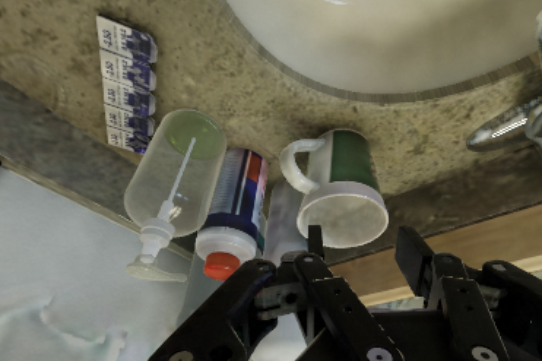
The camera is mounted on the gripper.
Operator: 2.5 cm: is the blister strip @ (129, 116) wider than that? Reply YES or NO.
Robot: YES
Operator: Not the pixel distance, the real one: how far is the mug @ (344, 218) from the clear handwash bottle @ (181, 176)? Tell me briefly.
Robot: ~17.9 cm
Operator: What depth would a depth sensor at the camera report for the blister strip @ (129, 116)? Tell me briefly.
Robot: The camera is 32.7 cm from the blister strip @ (129, 116).
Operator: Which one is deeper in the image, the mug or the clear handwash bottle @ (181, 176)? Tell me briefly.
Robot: The mug is the farther one.
